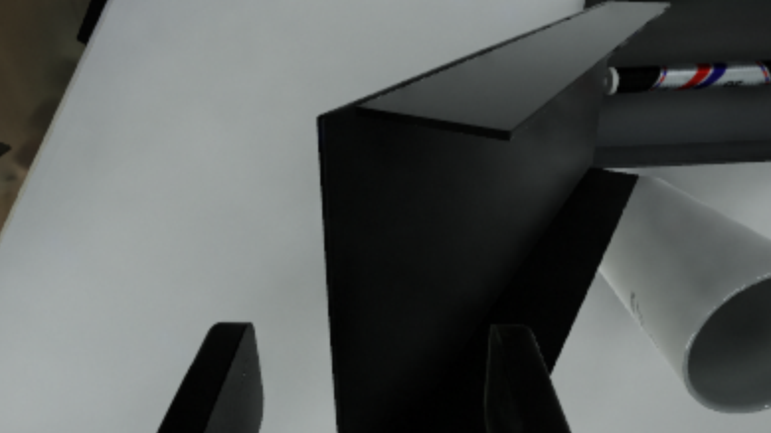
How far off is the white mug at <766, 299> from whoever took this picture in centimetres? No need to be exact. Number only.
=> 30
How far off is the spot at <105, 93> from whoever took this picture in centimetres? No need to be exact. Number only.
=> 30
Relative to the TCP, is the white mug off to the right? Return a boolean.
=> true
Which way is the spot at <105, 93>, left or right of the gripper jaws?
=> left
